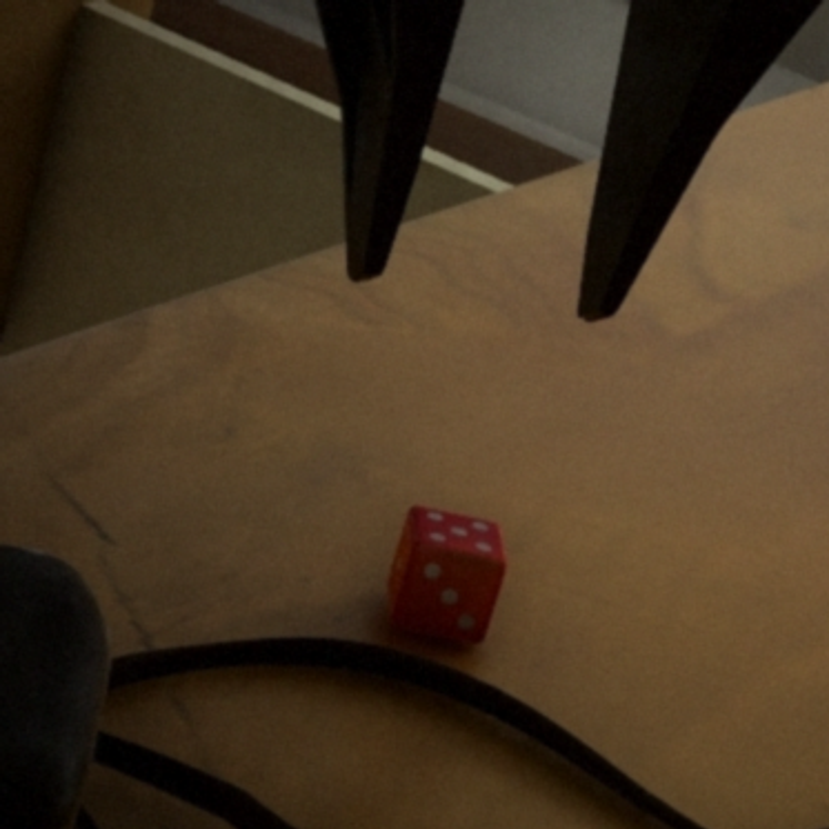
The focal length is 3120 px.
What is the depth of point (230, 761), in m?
0.44
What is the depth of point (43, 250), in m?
1.02
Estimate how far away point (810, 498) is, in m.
0.59
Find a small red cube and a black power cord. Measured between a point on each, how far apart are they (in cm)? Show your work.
Small red cube: at (443, 570), depth: about 48.9 cm
Black power cord: at (198, 654), depth: about 46.2 cm
Difference in the image plane: about 3.7 cm
Depth difference = 48.9 - 46.2 = 2.7 cm
Total distance = sqrt(difference in the image plane^2 + depth difference^2) = sqrt(3.7^2 + 2.7^2) = 4.6 cm
